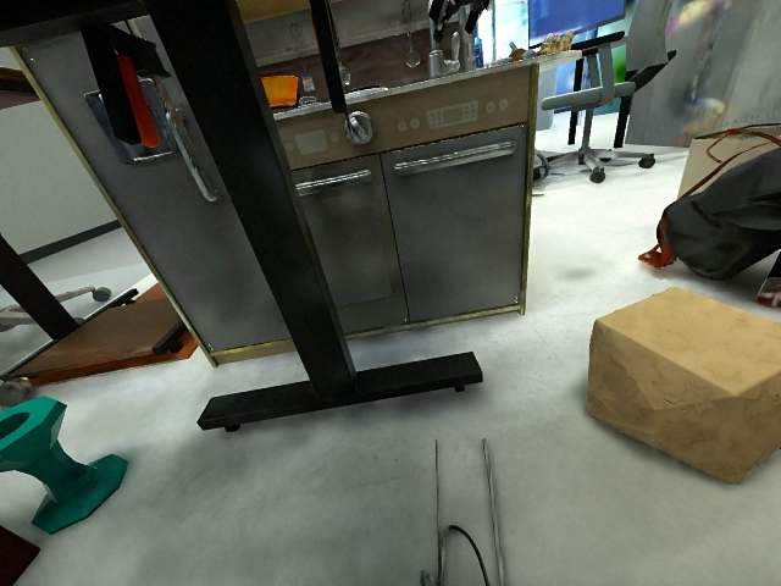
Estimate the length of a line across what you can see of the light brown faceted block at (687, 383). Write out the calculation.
Physical size ≈ 24.5 cm
Opposite edges: (663, 452), (717, 301)
Size in the image = sqrt((717 - 663)^2 + (452 - 301)^2) = 160 px
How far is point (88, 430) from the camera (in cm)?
72.7
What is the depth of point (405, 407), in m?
0.615
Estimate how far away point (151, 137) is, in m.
0.405
